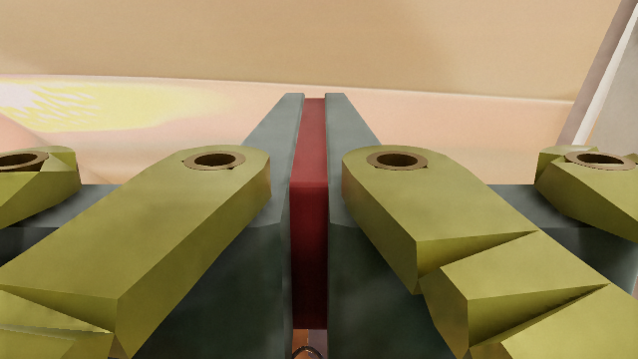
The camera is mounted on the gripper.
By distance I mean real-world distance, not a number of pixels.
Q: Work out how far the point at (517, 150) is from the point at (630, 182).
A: 6.3 inches or so.
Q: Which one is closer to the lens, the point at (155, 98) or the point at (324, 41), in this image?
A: The point at (324, 41) is closest.
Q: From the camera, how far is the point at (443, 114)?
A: That's 7.0 inches.
